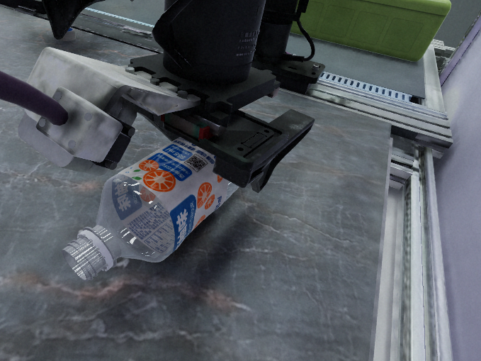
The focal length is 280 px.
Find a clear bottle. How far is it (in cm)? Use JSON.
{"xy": [144, 210], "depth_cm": 17.7}
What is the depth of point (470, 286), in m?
0.252
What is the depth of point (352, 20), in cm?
62.6
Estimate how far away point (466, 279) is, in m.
0.260
